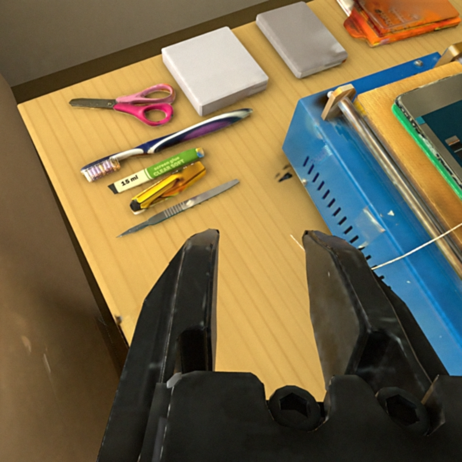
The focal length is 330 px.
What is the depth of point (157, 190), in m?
0.333
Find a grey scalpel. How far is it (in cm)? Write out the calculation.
Pixel: (194, 200)
Endpoints: (119, 236), (237, 180)
Apparent size = √((237 − 119)² + (236 − 180)²) = 131 px
True size ≈ 13.4 cm
Distance = focal length × true size ÷ apparent size = 330 × 13.4 ÷ 131 = 33.8 cm
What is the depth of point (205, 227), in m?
0.336
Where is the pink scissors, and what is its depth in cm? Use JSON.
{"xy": [133, 109], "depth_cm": 37.3}
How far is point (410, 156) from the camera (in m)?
0.251
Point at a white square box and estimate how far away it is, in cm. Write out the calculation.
Pixel: (219, 85)
Endpoints: (178, 84), (249, 54)
Apparent size = √((249 − 178)² + (84 − 54)²) = 77 px
True size ≈ 9.4 cm
Distance = focal length × true size ÷ apparent size = 330 × 9.4 ÷ 77 = 40.3 cm
